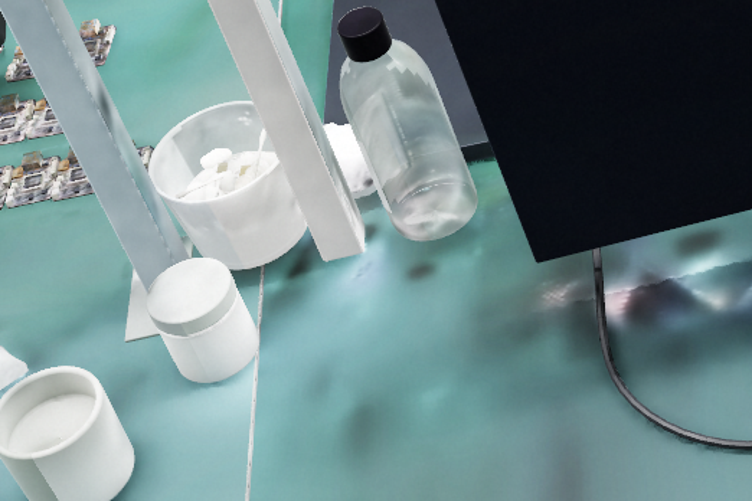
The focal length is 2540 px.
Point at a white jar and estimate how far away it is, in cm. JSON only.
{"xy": [208, 291], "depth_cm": 175.0}
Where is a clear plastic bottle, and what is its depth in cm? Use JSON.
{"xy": [408, 108], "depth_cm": 173.9}
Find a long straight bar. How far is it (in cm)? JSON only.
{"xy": [239, 12], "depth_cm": 168.2}
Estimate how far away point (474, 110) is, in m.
1.884
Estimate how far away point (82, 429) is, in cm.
168.0
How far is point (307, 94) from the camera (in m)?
1.762
